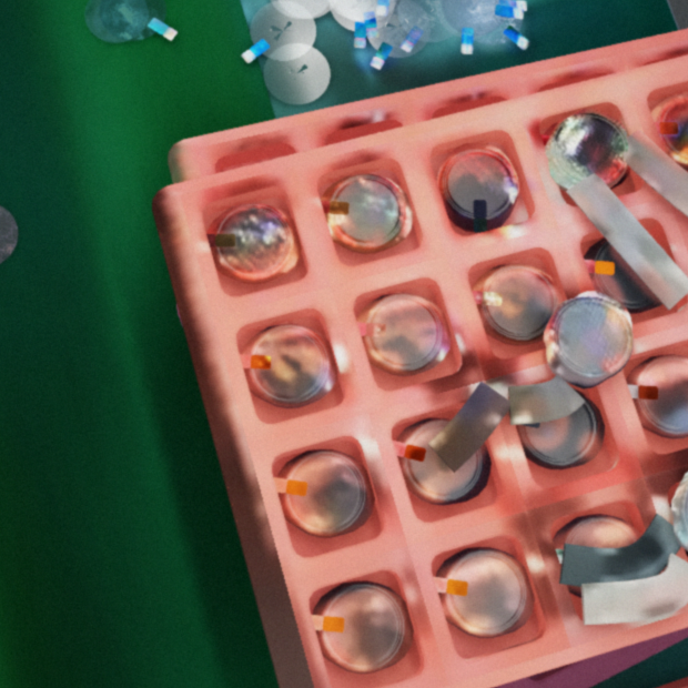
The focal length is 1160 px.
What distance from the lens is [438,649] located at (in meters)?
0.60

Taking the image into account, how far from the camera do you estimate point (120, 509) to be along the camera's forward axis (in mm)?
697

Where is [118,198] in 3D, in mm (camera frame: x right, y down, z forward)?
(-144, -93, 742)

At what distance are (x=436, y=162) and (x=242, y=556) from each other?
0.26m

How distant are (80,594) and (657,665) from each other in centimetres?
34.5

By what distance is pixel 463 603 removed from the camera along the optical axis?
613 millimetres

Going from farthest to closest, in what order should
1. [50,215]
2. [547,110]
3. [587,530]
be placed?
[50,215], [547,110], [587,530]

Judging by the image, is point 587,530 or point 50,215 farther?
point 50,215

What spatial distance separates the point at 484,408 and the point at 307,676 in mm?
167

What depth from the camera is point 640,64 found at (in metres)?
0.71

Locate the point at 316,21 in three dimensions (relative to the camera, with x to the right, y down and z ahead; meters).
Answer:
(-0.018, -0.215, 0.775)

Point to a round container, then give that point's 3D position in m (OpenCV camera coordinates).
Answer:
[374,637], at (0.016, 0.154, 0.607)

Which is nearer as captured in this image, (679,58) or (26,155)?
(679,58)

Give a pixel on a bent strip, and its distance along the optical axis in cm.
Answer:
(621, 596), 60.1 cm

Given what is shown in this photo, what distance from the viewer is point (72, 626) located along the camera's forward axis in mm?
680

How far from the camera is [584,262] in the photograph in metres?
0.65

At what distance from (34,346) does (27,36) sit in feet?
0.69

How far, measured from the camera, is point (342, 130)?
697 millimetres

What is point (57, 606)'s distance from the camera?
683 mm
